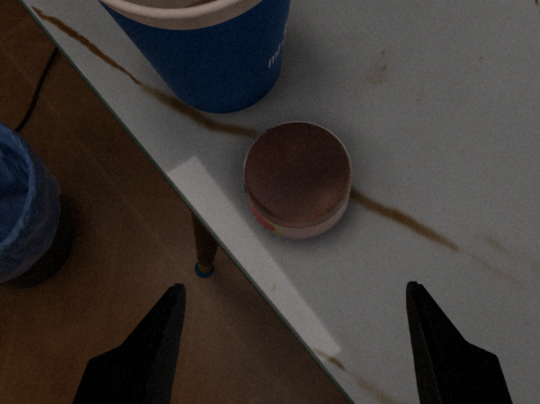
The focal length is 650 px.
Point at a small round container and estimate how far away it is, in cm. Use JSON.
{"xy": [281, 169], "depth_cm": 26.7}
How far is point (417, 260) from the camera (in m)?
0.284
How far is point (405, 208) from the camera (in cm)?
29.1
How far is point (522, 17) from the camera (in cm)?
32.0
